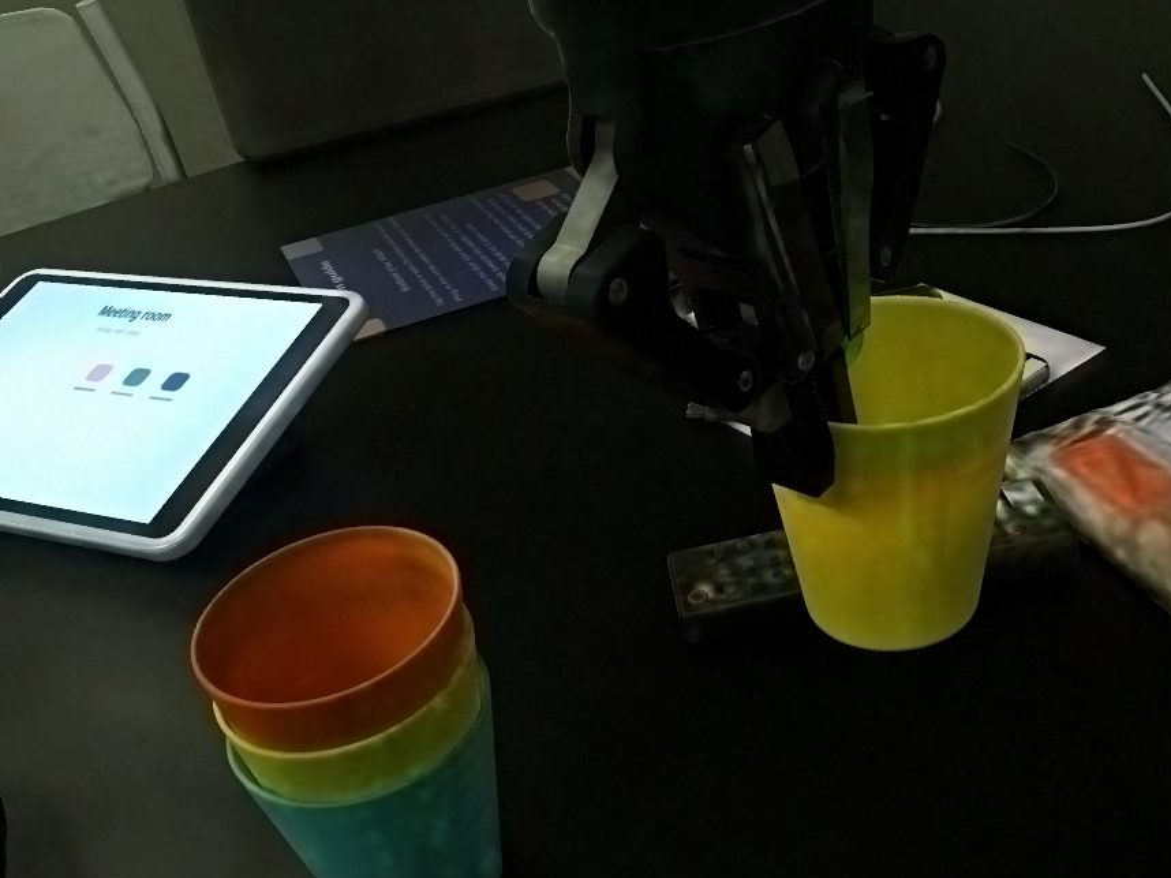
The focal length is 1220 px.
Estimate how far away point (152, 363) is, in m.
0.656
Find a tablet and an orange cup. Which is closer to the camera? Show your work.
Tablet: at (142, 467), depth ≈ 59.7 cm
Orange cup: at (306, 613), depth ≈ 39.0 cm
Comparison: 39.0 < 59.7
Answer: orange cup
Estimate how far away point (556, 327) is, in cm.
25.4
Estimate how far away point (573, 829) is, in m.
0.432
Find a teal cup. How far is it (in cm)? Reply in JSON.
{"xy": [397, 839], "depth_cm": 35.8}
